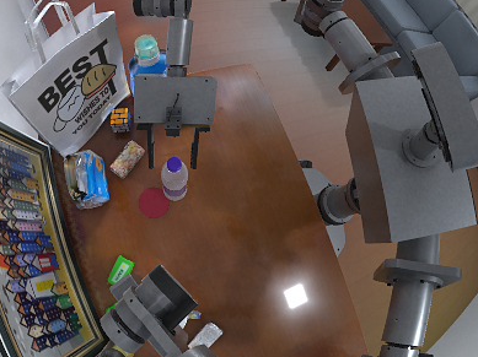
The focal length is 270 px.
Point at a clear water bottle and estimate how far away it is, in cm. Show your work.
Pixel: (175, 191)
Edges: (162, 180), (188, 180)
Apparent span = 188 - 162 = 26 px
Real span ≈ 5.7 cm
Distance = focal length · real span / apparent span = 270 · 5.7 / 26 = 59.2 cm
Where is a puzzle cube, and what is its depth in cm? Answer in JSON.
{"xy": [123, 124], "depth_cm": 71.0}
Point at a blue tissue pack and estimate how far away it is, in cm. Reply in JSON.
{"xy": [84, 176], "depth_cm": 61.8}
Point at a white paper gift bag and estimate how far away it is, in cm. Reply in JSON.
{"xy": [59, 95], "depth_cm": 50.6}
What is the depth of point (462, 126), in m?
0.208
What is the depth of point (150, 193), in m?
0.727
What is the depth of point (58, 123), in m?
0.554
